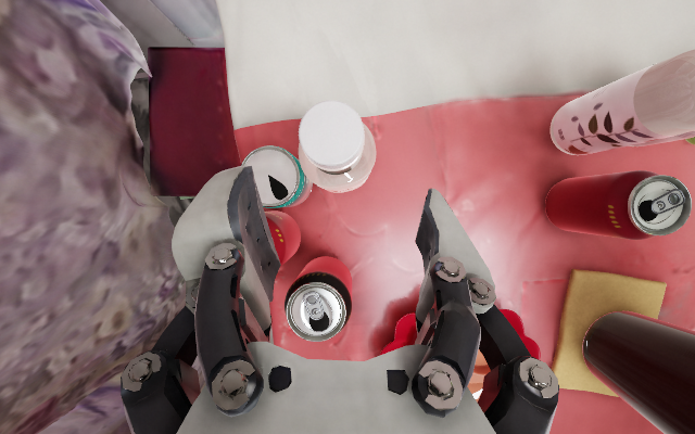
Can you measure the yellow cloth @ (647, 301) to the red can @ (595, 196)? ~20.1 cm
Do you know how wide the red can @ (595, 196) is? Close to 6.4 cm.
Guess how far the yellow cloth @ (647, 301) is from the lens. It's 36.9 cm away.
